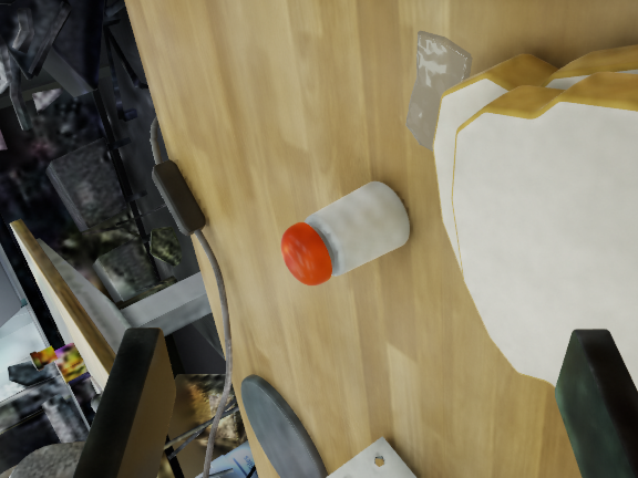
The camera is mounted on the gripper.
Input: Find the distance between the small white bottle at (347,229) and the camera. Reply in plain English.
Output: The small white bottle at (347,229) has a depth from the camera of 28.0 centimetres.
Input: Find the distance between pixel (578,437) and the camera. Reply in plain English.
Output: Pixel (578,437) has a depth from the camera of 12.7 centimetres.
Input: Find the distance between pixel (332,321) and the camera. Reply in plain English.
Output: Pixel (332,321) has a depth from the camera of 41.7 centimetres.
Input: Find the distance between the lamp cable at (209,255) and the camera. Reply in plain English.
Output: The lamp cable at (209,255) has a depth from the camera of 54.2 centimetres.
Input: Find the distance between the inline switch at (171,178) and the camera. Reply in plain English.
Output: The inline switch at (171,178) has a depth from the camera of 53.8 centimetres.
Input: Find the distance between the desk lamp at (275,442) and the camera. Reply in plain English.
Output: The desk lamp at (275,442) has a depth from the camera of 61.7 centimetres.
